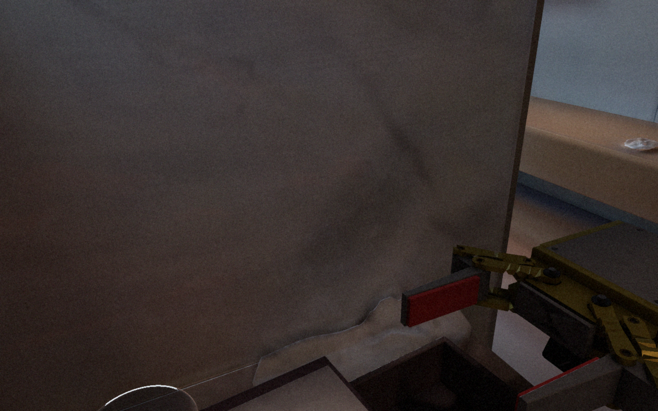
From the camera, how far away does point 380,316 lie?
59.7 centimetres

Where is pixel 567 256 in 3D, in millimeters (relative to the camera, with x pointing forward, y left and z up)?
(320, -161, -34)

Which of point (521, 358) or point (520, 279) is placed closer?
point (520, 279)

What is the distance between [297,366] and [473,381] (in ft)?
0.65

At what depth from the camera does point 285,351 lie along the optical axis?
0.55 meters

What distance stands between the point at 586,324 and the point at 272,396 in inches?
9.52

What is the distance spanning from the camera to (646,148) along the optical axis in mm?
1761

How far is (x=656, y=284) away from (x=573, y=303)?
5.2cm

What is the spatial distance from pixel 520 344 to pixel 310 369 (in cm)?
143.0

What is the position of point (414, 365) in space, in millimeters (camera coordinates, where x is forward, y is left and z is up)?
(465, -83, -157)

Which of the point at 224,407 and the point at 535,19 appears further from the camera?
the point at 535,19

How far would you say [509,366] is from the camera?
0.54 metres

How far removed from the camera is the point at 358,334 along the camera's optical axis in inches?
23.23

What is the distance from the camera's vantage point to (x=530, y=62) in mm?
580

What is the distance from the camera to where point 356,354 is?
56.1cm

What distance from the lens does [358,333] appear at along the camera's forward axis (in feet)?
1.94

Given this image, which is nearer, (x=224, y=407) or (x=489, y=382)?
(x=224, y=407)
